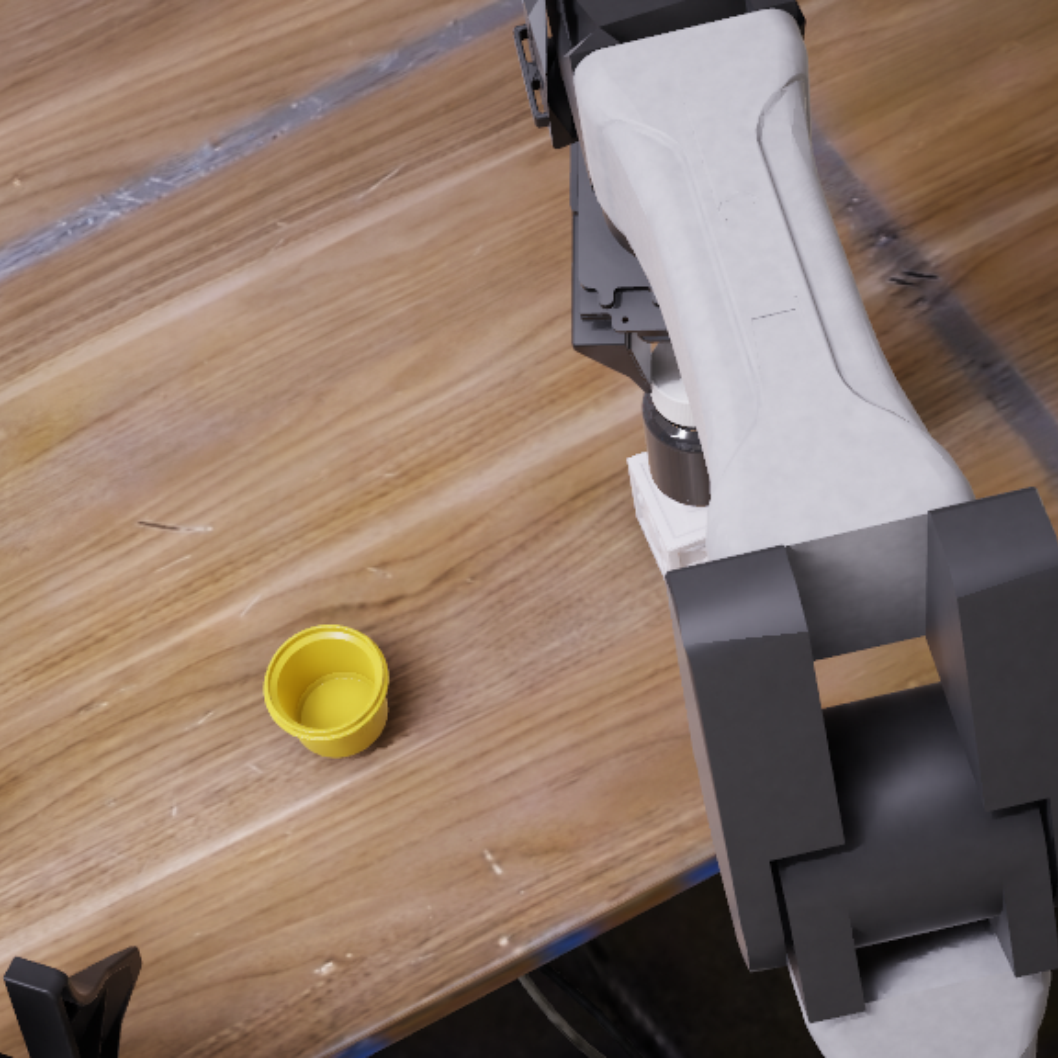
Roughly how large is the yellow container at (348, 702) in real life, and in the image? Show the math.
True size ~ 5.9 cm
Edge pixels: (326, 624), (326, 756)
Size in pixels = 756 - 624 = 132 px
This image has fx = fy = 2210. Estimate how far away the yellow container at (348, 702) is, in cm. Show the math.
Distance = focal length * true size / size in pixels = 2210 * 5.9 / 132 = 98.8 cm
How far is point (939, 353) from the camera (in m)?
1.054
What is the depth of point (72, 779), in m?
1.013
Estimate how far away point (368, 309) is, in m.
1.120
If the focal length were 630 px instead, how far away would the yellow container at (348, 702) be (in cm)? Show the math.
Distance = focal length * true size / size in pixels = 630 * 5.9 / 132 = 28.2 cm
